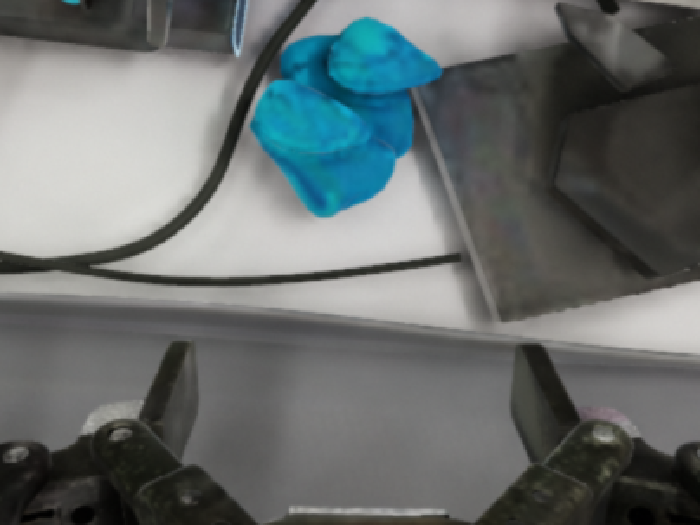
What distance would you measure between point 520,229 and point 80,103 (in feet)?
0.635

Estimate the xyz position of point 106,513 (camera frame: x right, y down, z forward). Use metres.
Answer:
(-0.049, 0.051, 0.154)

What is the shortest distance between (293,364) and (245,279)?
0.040 m

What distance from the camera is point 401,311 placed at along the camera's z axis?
31.4 cm

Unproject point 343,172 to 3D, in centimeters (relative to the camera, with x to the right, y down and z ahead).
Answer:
(-0.2, -3.4, 28.2)

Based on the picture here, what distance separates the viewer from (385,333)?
0.294 metres

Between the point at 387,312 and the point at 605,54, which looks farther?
the point at 387,312

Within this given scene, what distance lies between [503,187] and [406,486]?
126 mm

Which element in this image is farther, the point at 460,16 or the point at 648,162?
the point at 460,16

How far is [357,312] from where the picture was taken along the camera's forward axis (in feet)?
1.029

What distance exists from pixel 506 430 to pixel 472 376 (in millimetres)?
25

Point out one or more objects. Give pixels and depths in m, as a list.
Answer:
- thin cable (148, 279): 0.301 m
- long cable (241, 116): 0.303 m

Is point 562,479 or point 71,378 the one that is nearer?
point 562,479

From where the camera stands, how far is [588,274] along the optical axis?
301 millimetres

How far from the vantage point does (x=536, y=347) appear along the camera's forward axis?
0.192m

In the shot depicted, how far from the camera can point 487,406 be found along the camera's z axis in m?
0.308

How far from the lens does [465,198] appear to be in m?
0.303

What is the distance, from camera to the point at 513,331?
314 mm
